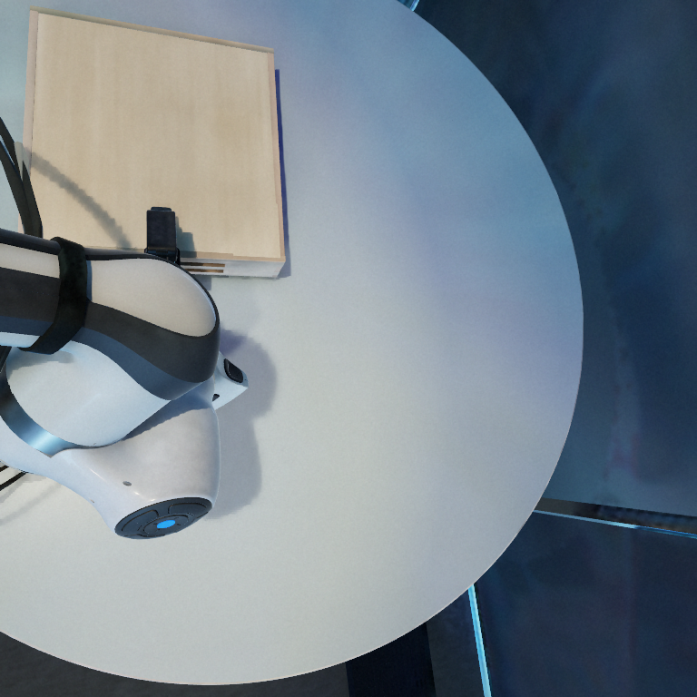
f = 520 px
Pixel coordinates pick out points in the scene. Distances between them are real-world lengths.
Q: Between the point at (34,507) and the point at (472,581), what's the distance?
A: Straight line: 541 mm.
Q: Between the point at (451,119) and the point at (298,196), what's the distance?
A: Straight line: 299 mm.
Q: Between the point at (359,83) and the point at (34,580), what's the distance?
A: Straight line: 767 mm.
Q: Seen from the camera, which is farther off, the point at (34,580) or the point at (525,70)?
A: The point at (525,70), it's more distant.
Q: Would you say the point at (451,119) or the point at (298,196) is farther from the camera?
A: The point at (451,119) is deeper.
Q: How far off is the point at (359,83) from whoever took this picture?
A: I'd estimate 785 mm.
